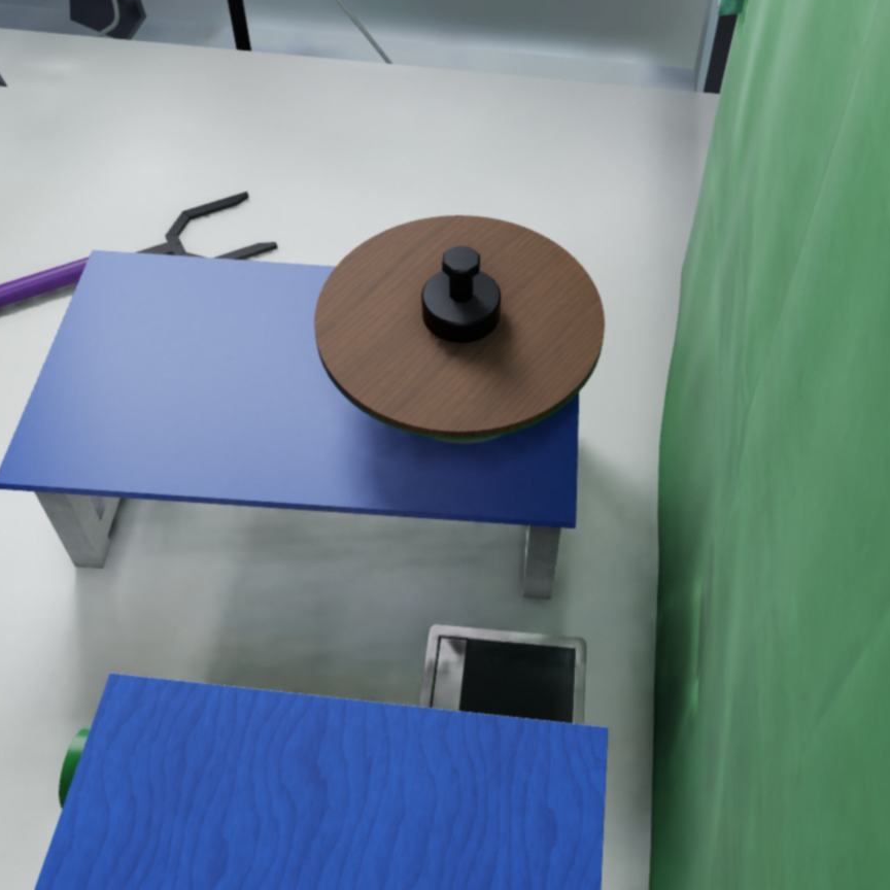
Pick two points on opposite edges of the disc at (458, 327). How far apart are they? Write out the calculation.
Real size ≈ 15.5 cm
Opposite edges: (314, 327), (604, 327)
Size in pixels = 604 - 314 = 290 px
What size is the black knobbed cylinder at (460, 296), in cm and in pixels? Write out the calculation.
Real size ≈ 5.1 cm
Opposite edges: (460, 246), (460, 343)
Size in pixels = 343 - 246 = 97 px
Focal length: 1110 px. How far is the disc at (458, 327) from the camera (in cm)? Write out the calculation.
Depth = focal length * real size / size in pixels = 1110 * 15.5 / 290 = 59.3 cm
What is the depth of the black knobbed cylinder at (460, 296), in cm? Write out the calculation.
Depth = focal length * real size / size in pixels = 1110 * 5.1 / 97 = 58.4 cm
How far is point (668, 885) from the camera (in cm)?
56.6
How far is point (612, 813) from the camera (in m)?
0.608
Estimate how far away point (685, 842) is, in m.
0.553
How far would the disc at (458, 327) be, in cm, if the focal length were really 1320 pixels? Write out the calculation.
Depth = focal length * real size / size in pixels = 1320 * 15.5 / 290 = 70.6 cm
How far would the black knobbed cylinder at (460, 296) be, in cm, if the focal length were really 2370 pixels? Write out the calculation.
Depth = focal length * real size / size in pixels = 2370 * 5.1 / 97 = 124.6 cm
